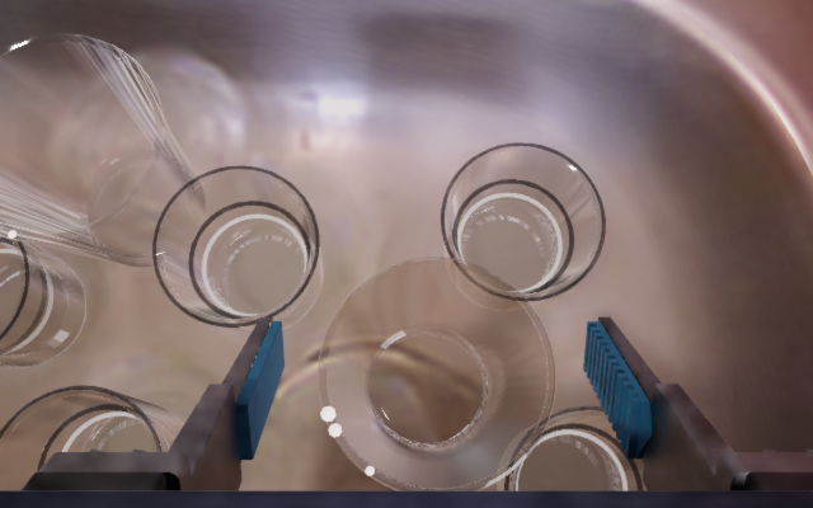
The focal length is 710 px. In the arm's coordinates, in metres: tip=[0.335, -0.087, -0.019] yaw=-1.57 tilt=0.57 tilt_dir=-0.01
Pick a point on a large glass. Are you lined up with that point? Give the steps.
Large glass: pixel (447, 372)
Where the gripper would land: (426, 363)
Gap right in the picture ≈ 0.009 m
Gap up in the picture ≈ -0.004 m
Picture right, in the arm's axes = (cos(yaw), sin(yaw)) = (cos(-1.57), sin(-1.57)) = (0.001, -1.000)
Picture up, in the arm's axes = (-sin(yaw), cos(yaw)) = (1.000, 0.001)
Move = gap right * picture right + gap up * picture up = 0.009 * (0.001, -1.000) + (-0.004) * (1.000, 0.001) = (-0.004, -0.009) m
New position = tip + move = (0.335, -0.087) + (-0.004, -0.009) = (0.331, -0.096) m
Length of the move = sqrt((-0.004)^2 + (-0.009)^2) = 0.010 m
Lined up (within 0.02 m)? 0.010 < 0.02, so yes
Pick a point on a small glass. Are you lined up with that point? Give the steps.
Small glass: pixel (254, 248)
Where the gripper would land: (426, 363)
Gap right in the picture ≈ -0.071 m
Gap up in the picture ≈ 0.047 m
Picture right, in the arm's axes = (cos(yaw), sin(yaw)) = (cos(-1.57), sin(-1.57)) = (0.001, -1.000)
Picture up, in the arm's axes = (-sin(yaw), cos(yaw)) = (1.000, 0.001)
Move = gap right * picture right + gap up * picture up = -0.071 * (0.001, -1.000) + 0.047 * (1.000, 0.001) = (0.047, 0.071) m
New position = tip + move = (0.335, -0.087) + (0.047, 0.071) = (0.382, -0.016) m
Length of the move = sqrt(0.047^2 + 0.071^2) = 0.085 m
Lined up (within 0.02 m)? 0.085 >= 0.02, so no
